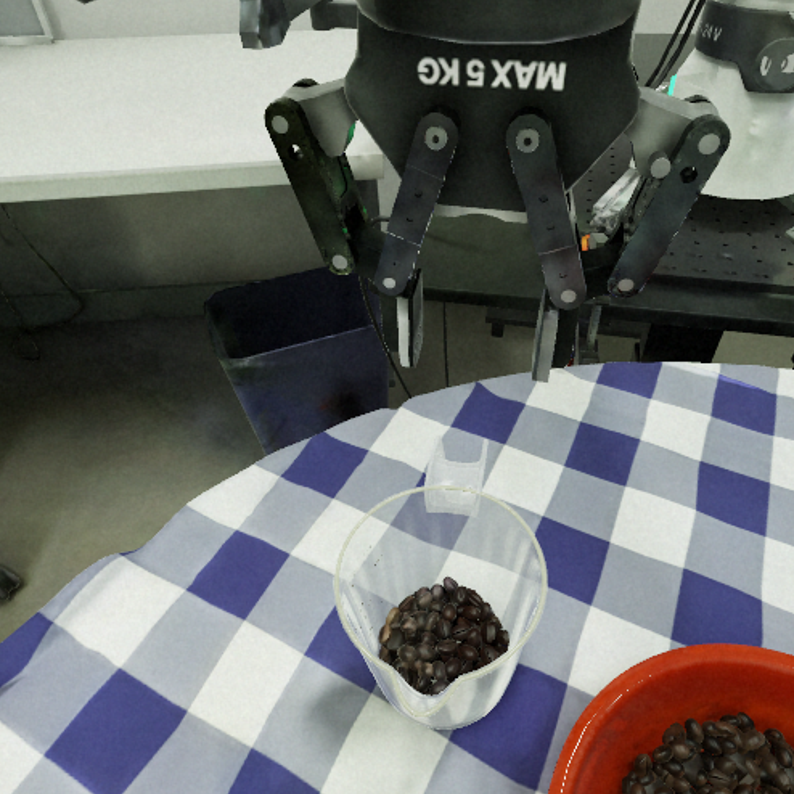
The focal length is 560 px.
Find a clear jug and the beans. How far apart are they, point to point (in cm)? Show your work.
Clear jug: pixel (407, 537), depth ≈ 26.4 cm
Beans: pixel (442, 643), depth ≈ 25.7 cm
Offset across the image ≈ 5.0 cm
Depth offset = 26.4 − 25.7 = 0.7 cm
Distance = √(offset across the image² + depth offset²) = √(5.0² + 0.7²) = 5.0 cm
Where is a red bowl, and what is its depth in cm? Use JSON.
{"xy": [716, 690], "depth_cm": 23.1}
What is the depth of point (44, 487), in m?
1.285
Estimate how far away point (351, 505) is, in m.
0.347
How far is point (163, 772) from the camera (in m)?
0.247
